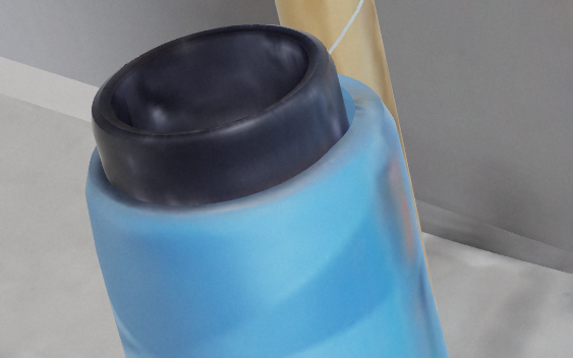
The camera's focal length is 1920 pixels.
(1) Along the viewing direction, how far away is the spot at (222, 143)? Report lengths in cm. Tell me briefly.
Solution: Depth: 24.4 cm.
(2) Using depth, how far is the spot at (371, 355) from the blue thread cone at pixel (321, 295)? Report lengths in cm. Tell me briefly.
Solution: About 1.3 cm, straight-line.
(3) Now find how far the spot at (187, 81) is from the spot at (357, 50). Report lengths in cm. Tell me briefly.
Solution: That's roughly 7.1 cm.
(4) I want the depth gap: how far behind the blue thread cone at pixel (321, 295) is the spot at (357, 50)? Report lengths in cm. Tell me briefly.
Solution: Depth difference is 8.5 cm.
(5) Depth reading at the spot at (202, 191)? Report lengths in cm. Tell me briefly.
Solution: Somewhere near 24.7 cm.
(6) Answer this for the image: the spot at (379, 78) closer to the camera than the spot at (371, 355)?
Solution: No.
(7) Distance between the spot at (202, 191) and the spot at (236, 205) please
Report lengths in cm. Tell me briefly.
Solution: I'd say 0.5 cm.
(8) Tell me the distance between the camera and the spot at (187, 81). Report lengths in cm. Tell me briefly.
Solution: Around 27.2 cm.
